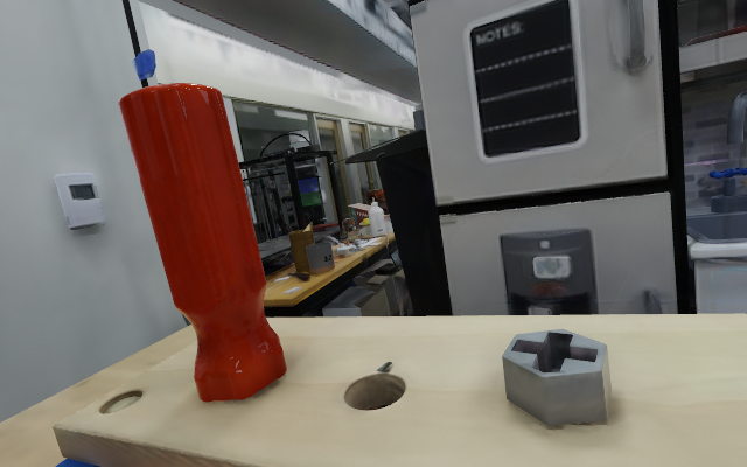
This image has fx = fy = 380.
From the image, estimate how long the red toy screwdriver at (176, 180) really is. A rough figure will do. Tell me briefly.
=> Around 0.08 m long.
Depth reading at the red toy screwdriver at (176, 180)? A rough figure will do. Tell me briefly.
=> I'd estimate 0.09 m.
